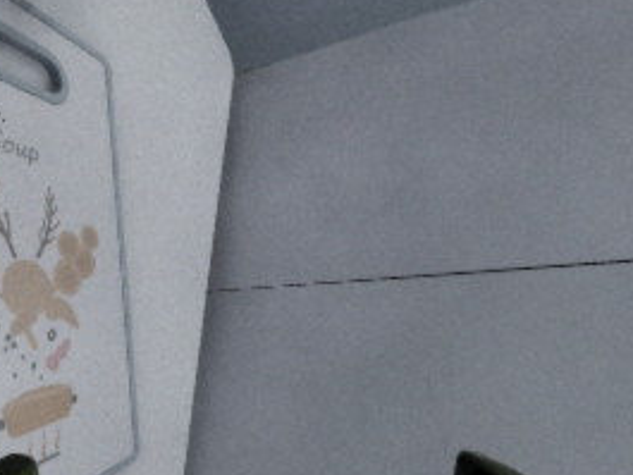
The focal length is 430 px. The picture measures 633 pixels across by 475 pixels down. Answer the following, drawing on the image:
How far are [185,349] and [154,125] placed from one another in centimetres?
25.6

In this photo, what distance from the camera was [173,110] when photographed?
51.5 centimetres

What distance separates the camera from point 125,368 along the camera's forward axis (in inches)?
13.53

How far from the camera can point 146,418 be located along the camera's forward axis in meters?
0.380

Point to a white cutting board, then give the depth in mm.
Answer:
(3, 292), 240 mm

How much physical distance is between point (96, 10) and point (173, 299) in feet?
0.947

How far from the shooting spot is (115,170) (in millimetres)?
370

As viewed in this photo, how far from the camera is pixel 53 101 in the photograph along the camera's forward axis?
308 mm

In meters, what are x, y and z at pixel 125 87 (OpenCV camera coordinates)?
(-0.198, -0.146, 0.424)

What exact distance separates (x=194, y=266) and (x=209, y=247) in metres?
0.052

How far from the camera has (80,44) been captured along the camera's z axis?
348mm

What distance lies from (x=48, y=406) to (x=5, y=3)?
27.7 cm

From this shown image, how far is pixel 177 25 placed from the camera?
0.557 metres

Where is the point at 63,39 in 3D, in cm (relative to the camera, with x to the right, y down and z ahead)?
(-20.4, -15.3, 33.1)

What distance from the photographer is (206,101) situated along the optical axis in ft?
2.019
